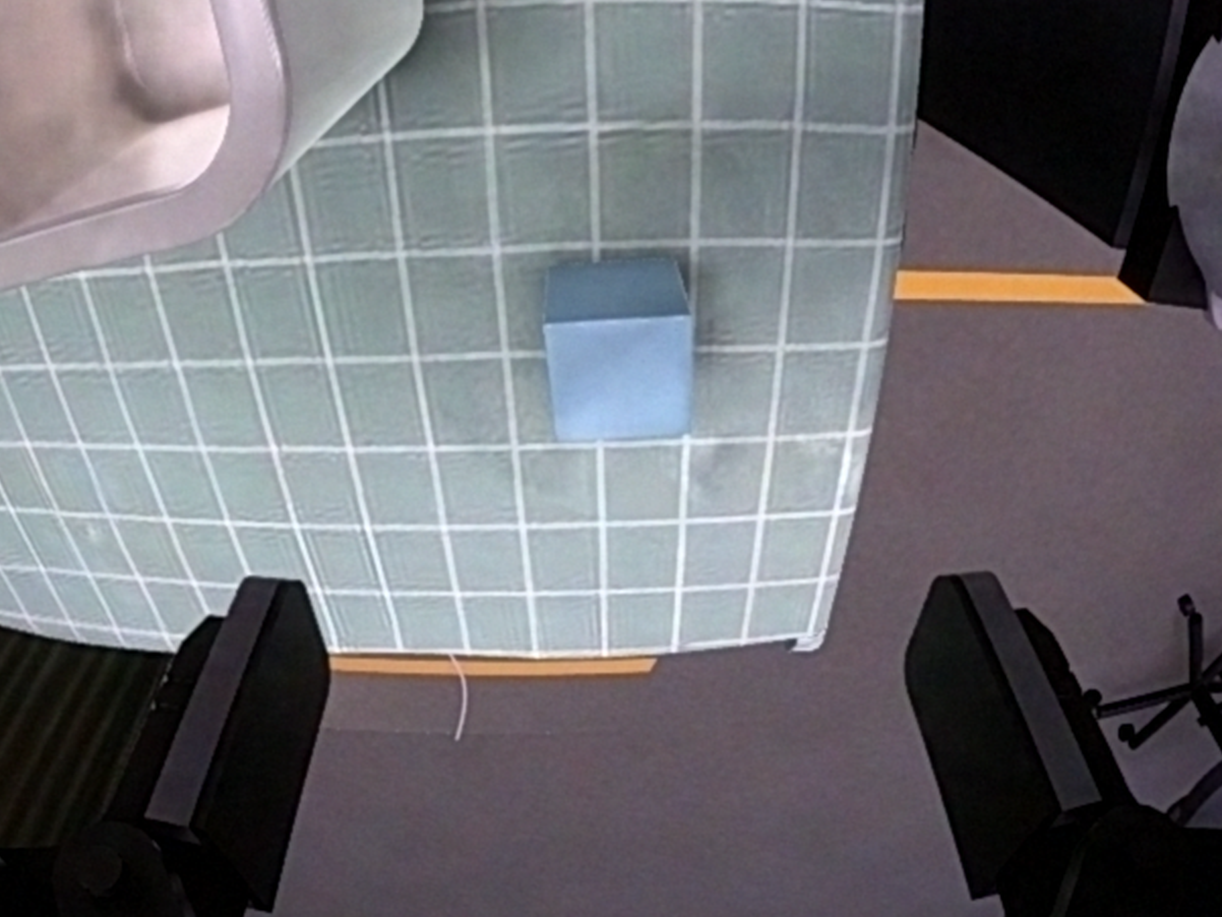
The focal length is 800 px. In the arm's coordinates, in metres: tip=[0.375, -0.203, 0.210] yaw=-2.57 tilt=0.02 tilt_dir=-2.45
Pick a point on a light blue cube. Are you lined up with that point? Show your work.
Light blue cube: at (615, 346)
Where the gripper would land: (589, 150)
Error right in the image ≈ 0.008 m
Error up in the image ≈ -0.056 m
Image right, in the arm's axes = (cos(yaw), sin(yaw)) = (cos(-2.57), sin(-2.57)) = (-0.841, -0.541)
Image up, in the arm's axes = (-sin(yaw), cos(yaw)) = (0.541, -0.841)
Move = error right × image right + error up × image up = 0.008 × (-0.841, -0.541) + (-0.056) × (0.541, -0.841) = (-0.037, 0.043) m
Target = tip + move = (0.375, -0.203) + (-0.037, 0.043) = (0.338, -0.160) m
Distance to move = √((-0.037)² + 0.043²) = 0.057 m
Lined up (within 0.02 m)? 0.057 ≥ 0.02, so no
